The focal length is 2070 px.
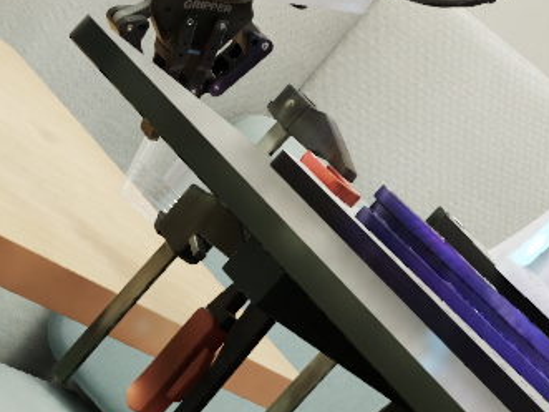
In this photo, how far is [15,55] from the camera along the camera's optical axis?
1938mm

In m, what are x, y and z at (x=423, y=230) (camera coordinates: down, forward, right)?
(0.014, 1.186, 0.085)

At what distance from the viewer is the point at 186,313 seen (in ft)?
5.16

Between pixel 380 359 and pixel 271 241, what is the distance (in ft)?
0.32

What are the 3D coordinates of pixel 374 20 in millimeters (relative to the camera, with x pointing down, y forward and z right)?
(-222, 2483, 120)

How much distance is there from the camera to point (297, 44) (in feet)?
8.02

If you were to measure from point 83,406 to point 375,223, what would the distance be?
1.34 meters

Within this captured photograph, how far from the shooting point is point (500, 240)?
233.5 centimetres

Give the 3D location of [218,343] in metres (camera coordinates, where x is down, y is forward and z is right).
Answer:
(0.083, 1.260, -0.034)

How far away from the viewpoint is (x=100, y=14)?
2166 millimetres

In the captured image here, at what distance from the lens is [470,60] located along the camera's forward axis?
94.96 inches

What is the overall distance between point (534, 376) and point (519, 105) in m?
1.25

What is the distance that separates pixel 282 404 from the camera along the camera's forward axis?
1464 mm

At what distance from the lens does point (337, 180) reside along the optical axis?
1.23 meters

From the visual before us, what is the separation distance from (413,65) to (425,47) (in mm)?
26

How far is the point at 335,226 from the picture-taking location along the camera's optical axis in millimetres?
1182
